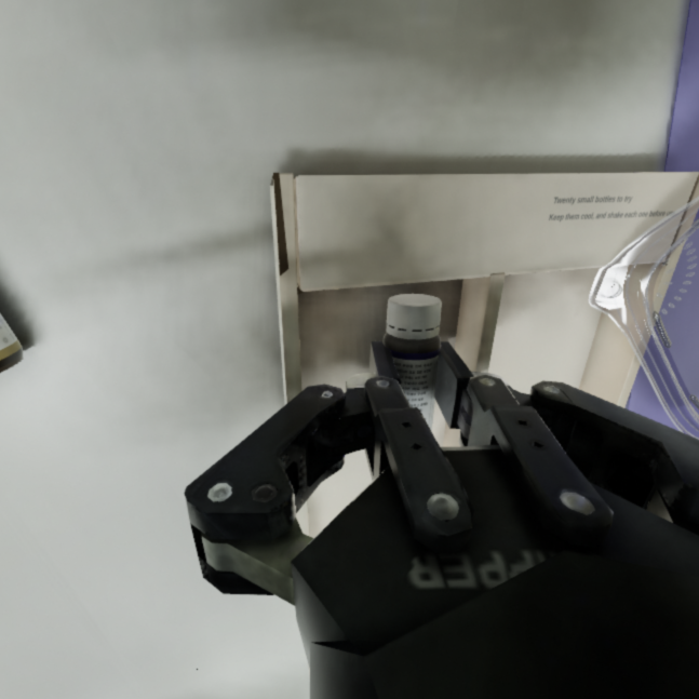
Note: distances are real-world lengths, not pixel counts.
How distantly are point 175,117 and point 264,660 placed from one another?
0.307m

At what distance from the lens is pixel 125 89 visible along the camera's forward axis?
0.124 metres

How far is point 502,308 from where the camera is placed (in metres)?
0.194

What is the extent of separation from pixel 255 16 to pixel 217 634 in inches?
11.83

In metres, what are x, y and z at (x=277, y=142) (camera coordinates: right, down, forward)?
(-0.026, -0.074, 0.142)

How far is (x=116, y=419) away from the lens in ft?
0.517

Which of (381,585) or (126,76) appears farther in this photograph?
(126,76)

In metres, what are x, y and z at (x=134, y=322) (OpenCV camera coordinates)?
(-0.084, -0.010, 0.147)

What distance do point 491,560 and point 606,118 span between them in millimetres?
196

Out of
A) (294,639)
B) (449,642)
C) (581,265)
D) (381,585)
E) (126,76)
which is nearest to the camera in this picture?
(449,642)

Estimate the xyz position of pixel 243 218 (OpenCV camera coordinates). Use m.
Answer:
(-0.040, -0.049, 0.147)

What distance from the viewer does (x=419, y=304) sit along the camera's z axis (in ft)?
0.486

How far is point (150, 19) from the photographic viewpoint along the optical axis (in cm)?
12.1

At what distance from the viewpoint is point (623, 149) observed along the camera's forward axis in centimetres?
18.5

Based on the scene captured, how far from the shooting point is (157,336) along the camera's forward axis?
0.151 meters

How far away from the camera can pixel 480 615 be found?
1.59 inches

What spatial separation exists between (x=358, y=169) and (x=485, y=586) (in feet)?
0.471

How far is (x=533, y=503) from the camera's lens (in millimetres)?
77

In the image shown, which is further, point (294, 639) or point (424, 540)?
point (294, 639)

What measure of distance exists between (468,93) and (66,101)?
140mm

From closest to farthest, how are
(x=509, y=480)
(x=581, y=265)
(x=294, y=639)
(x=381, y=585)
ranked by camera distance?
(x=381, y=585) < (x=509, y=480) < (x=581, y=265) < (x=294, y=639)

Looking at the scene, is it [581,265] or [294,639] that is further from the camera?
[294,639]

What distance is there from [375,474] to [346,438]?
17mm
